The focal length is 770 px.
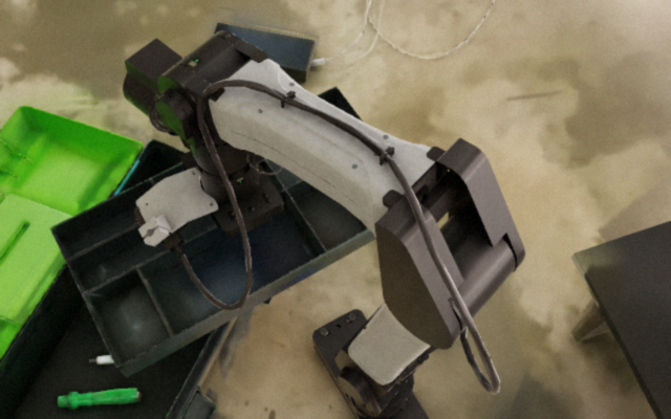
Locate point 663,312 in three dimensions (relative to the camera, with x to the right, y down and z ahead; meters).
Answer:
(0.373, 0.117, 0.880)

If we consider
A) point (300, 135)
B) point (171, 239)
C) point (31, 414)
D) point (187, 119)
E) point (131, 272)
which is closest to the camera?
point (300, 135)

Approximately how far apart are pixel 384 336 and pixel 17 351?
0.41 meters

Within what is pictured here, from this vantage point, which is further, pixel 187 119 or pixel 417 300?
pixel 187 119

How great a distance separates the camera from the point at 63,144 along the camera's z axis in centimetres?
103.8

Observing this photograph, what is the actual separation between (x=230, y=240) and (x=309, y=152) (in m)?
0.34

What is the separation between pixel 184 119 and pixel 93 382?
43.5 centimetres

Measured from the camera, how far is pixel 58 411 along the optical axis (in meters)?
0.89

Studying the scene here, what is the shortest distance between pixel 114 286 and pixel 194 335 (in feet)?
0.33

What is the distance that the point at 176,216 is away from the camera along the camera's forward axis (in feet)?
2.45

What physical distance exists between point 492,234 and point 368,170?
99mm

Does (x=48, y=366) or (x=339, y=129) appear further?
(x=48, y=366)

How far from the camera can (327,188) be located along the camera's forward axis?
0.56 m

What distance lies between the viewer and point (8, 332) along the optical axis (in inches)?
35.30

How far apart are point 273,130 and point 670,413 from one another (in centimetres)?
55.6

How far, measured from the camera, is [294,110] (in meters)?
0.57

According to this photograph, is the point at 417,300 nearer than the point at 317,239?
Yes

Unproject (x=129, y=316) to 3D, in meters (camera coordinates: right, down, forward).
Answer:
(-0.218, 0.114, 0.818)

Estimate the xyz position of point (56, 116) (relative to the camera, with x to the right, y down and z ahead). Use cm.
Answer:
(-36.7, -12.2, 101.5)

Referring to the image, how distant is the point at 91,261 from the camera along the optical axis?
0.84 m

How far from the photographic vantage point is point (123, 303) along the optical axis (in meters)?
0.83

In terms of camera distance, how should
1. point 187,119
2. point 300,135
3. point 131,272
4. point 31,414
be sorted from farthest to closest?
1. point 31,414
2. point 131,272
3. point 187,119
4. point 300,135

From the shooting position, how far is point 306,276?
83.6cm
